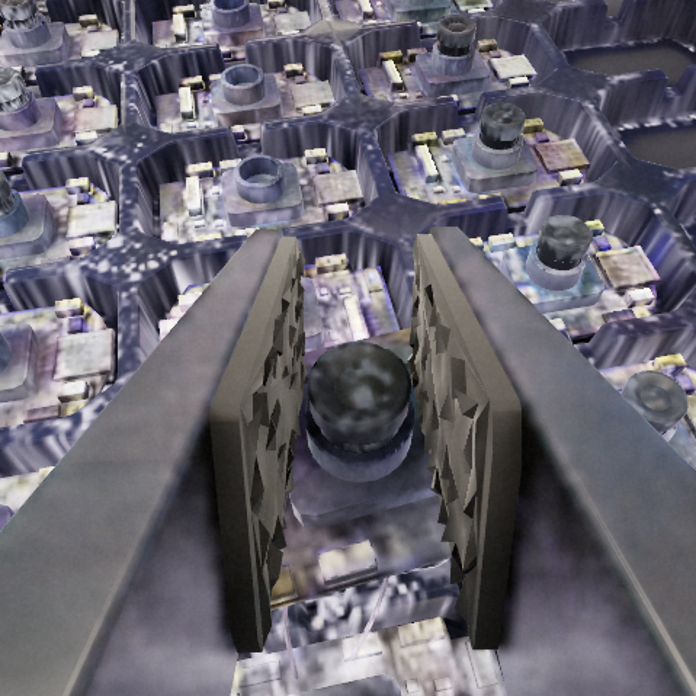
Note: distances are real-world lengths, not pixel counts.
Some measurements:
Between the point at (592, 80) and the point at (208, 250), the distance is 0.15 m.
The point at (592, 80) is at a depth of 0.23 m.
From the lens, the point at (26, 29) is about 0.25 m away.
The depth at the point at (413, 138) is 0.23 m.
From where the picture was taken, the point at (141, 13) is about 0.27 m away.
